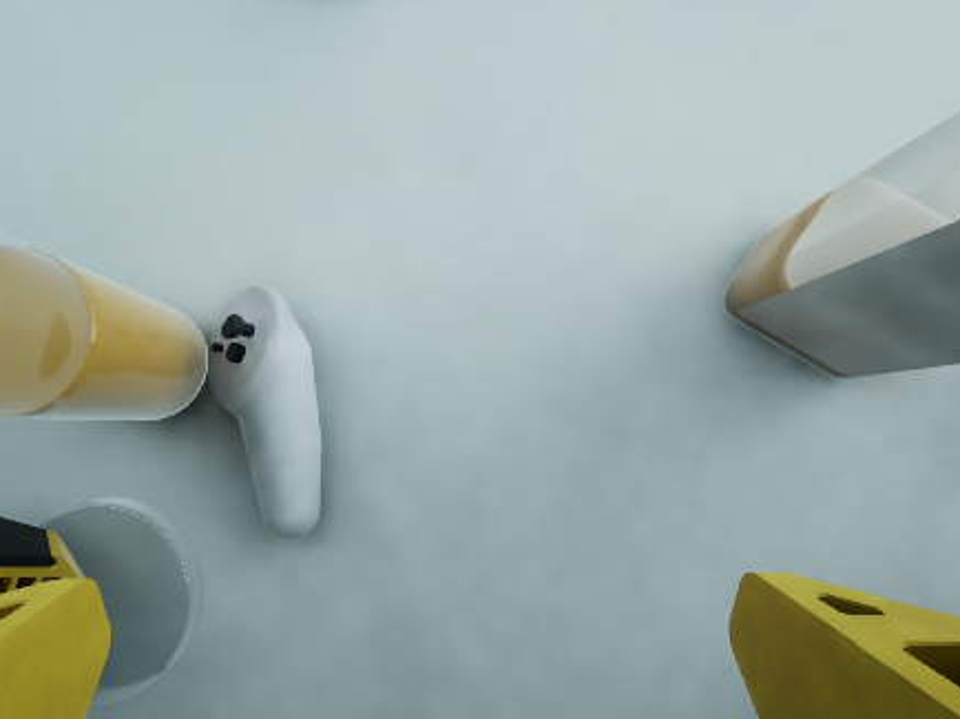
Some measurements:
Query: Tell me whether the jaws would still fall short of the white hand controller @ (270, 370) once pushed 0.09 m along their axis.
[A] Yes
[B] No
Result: A
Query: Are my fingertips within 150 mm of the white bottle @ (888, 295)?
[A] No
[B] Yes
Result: A
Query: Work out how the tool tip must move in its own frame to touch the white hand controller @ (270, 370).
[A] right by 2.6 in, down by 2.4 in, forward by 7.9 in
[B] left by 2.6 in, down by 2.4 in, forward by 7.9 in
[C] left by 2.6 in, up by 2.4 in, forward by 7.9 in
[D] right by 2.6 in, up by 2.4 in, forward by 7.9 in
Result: B
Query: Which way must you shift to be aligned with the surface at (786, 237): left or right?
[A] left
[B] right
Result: B
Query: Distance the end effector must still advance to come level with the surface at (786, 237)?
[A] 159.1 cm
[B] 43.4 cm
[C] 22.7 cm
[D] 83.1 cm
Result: C
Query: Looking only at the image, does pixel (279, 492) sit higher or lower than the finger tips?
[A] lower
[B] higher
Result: B
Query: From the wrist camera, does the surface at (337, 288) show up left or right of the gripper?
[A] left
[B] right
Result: A
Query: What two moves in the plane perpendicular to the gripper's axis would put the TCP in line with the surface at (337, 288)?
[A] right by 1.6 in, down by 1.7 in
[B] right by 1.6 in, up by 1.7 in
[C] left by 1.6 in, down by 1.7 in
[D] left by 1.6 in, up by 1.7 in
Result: C
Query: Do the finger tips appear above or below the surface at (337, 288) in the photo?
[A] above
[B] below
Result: B
